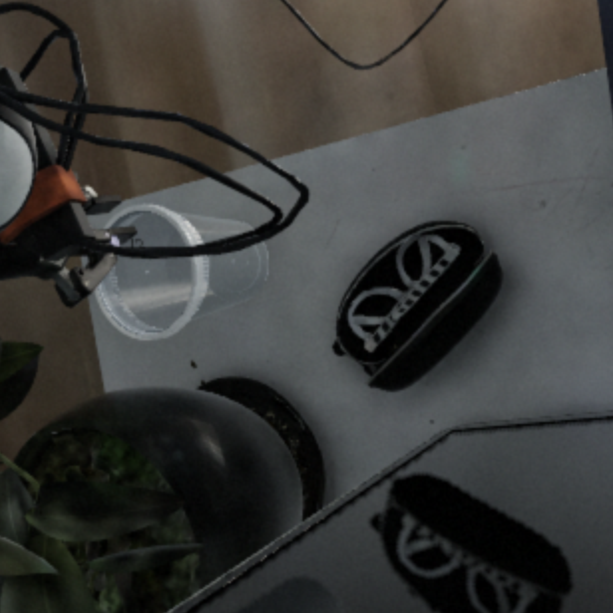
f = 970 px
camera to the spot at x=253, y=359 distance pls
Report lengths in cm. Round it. about 96 cm
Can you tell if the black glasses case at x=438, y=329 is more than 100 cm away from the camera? no
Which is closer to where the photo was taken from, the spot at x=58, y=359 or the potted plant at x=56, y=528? the potted plant at x=56, y=528
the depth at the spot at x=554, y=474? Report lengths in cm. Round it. about 63 cm
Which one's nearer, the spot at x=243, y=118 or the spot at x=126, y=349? the spot at x=126, y=349
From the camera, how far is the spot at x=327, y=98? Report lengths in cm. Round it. about 157 cm
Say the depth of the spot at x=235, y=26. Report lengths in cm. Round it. about 164 cm
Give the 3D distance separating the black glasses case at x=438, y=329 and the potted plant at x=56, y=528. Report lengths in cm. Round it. about 33 cm
